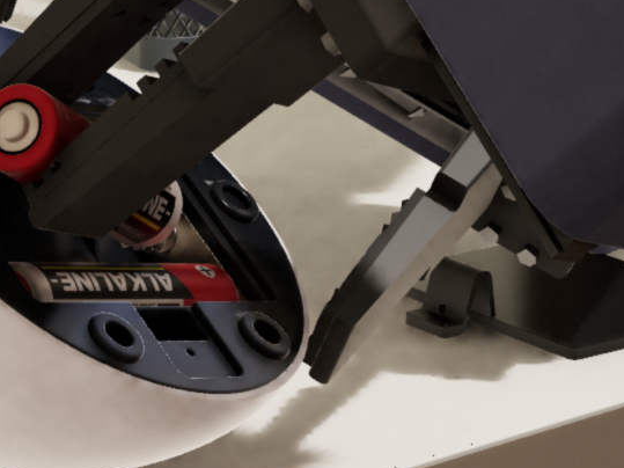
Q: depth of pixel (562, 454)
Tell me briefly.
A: Roughly 57.1cm.
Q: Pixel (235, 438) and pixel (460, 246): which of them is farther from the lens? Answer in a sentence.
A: I'd go with pixel (460, 246).
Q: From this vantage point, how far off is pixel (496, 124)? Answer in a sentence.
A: Its depth is about 43.6cm.
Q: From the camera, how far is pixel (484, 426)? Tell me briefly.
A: 56.5cm.
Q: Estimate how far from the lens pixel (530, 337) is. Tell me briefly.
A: Roughly 60.9cm from the viewpoint.
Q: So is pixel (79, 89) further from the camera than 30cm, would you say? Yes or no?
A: Yes.
